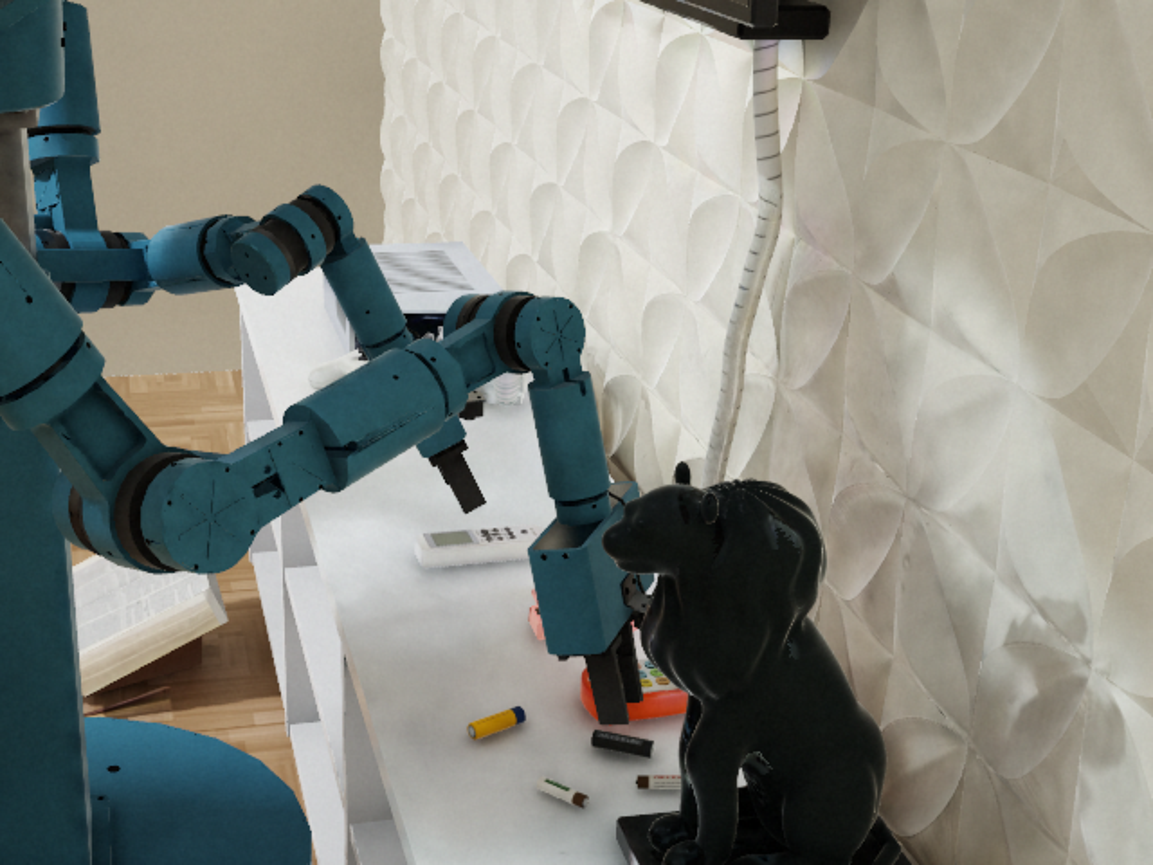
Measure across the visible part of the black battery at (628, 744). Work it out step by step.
Actual size ~ 5.1 cm
Opposite edges: (590, 737), (653, 749)
Apparent size = sqrt((653 - 590)**2 + (749 - 737)**2) = 64 px
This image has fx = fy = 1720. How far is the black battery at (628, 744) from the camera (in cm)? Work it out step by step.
Depth = focal length * actual size / apparent size = 1720 * 5.1 / 64 = 137.1 cm
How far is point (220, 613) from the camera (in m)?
2.431
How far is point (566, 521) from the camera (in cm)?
128.5
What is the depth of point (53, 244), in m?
1.639
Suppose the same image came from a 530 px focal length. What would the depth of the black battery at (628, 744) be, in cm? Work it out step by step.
Depth = focal length * actual size / apparent size = 530 * 5.1 / 64 = 42.2 cm
